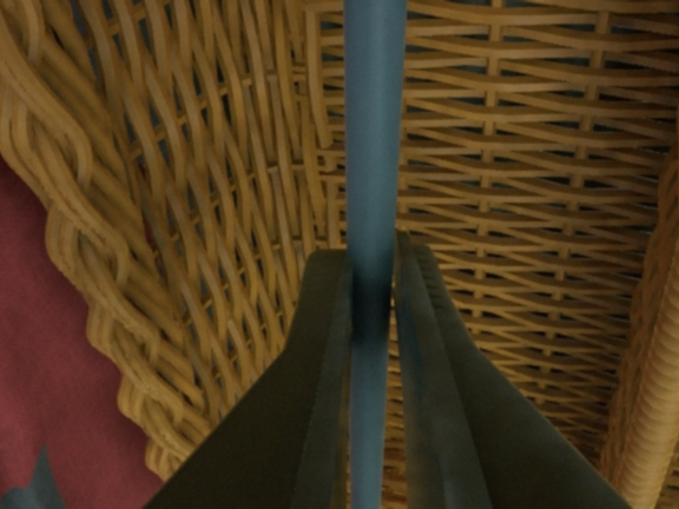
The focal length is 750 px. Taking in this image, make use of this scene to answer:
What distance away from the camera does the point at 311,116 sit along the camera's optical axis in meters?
0.167

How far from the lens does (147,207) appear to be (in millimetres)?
151

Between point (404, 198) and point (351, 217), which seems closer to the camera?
point (351, 217)

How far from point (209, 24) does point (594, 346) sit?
0.403ft

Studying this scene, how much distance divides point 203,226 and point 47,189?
0.045 metres

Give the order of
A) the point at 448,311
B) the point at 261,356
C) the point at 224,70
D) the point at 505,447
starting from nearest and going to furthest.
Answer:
1. the point at 505,447
2. the point at 448,311
3. the point at 224,70
4. the point at 261,356

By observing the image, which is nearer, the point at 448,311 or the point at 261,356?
the point at 448,311

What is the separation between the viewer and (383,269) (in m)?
0.097

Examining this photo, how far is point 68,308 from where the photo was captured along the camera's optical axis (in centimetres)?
16.7

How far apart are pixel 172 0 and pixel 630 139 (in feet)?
0.304

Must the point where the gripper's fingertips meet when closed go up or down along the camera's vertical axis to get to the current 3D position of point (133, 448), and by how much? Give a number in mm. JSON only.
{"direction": "down", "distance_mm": 41}

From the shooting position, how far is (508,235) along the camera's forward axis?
18.2cm

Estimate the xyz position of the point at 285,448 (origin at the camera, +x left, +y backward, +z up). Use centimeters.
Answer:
(0.5, -6.4, -1.6)

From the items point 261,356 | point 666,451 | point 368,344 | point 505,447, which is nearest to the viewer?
point 505,447

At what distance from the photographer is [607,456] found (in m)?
0.192

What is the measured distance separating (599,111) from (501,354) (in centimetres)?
8.0

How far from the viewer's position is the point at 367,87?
7.8cm

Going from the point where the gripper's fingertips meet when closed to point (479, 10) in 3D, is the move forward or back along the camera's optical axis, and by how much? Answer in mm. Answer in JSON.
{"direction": "forward", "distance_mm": 32}

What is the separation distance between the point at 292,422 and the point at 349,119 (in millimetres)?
34

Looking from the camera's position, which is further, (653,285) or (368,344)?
(653,285)

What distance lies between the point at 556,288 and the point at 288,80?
0.263ft

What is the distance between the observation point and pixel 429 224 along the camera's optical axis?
0.589 feet

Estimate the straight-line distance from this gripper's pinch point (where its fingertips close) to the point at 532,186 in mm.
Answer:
72

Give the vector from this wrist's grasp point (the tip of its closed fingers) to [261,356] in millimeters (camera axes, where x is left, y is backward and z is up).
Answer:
(26, -98, -16)

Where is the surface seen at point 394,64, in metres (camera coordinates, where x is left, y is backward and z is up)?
(-0.006, -0.077, 0.020)

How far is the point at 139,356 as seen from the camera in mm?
156

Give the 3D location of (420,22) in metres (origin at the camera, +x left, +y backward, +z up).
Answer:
(-0.016, -0.146, 0.045)
